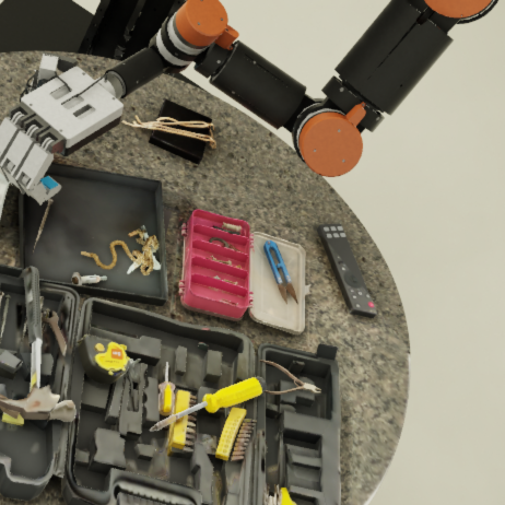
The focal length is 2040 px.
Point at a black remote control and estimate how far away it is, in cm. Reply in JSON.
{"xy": [354, 293], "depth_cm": 318.9}
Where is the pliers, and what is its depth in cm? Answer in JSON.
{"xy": [312, 388], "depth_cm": 303.4}
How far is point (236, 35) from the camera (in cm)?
295.4
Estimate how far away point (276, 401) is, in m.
3.03
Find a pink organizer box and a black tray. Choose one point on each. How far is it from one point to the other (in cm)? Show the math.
Pink organizer box: at (253, 292), depth: about 311.6 cm
Black tray: at (81, 209), depth: about 312.4 cm
Gap in the image plane: about 29.1 cm
Depth gap = 312.4 - 311.6 = 0.8 cm
Straight-line distance = sqrt(gap in the image plane^2 + depth gap^2) = sqrt(29.1^2 + 0.8^2) = 29.1 cm
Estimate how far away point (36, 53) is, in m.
3.29
